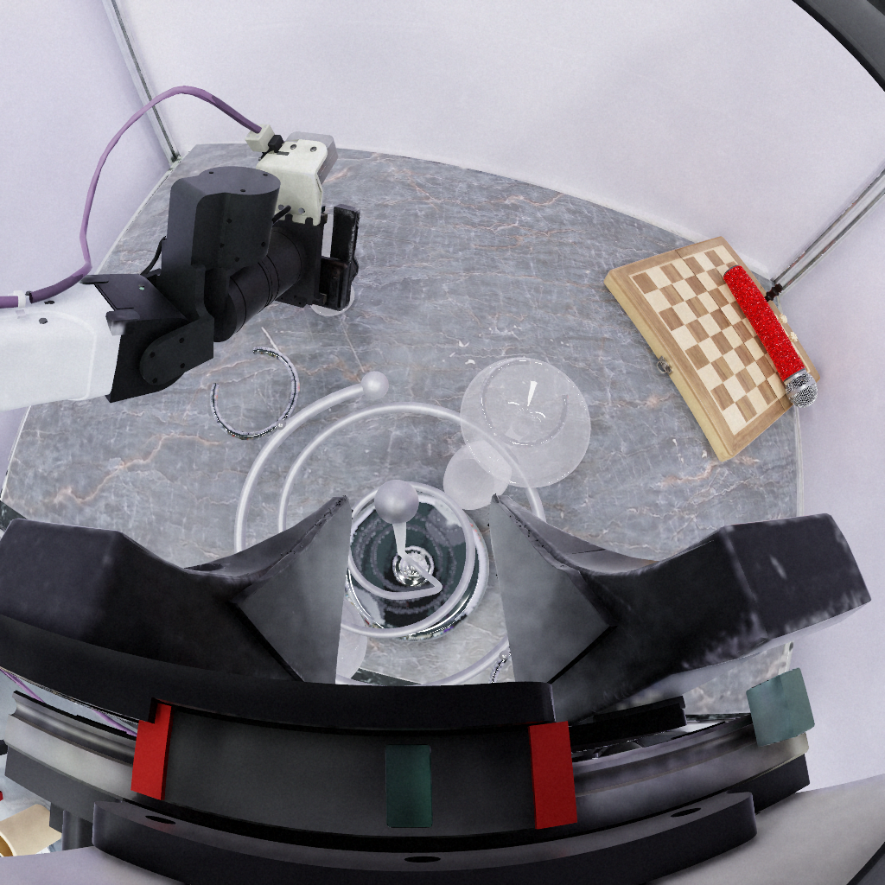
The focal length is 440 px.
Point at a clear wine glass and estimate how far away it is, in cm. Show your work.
Position in the image: (518, 407)
Edges: (460, 424), (584, 454)
Size in pixels = √((584 - 460)² + (454 - 424)²) = 128 px
True size ≈ 6.4 cm
Distance from the camera = focal length × true size / size in pixels = 440 × 6.4 / 128 = 22.0 cm
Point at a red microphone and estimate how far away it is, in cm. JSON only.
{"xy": [798, 394], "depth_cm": 46.1}
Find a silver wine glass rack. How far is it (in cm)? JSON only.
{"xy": [427, 552], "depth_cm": 40.4}
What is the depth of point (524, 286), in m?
0.532
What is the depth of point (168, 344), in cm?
22.4
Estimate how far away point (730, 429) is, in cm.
46.8
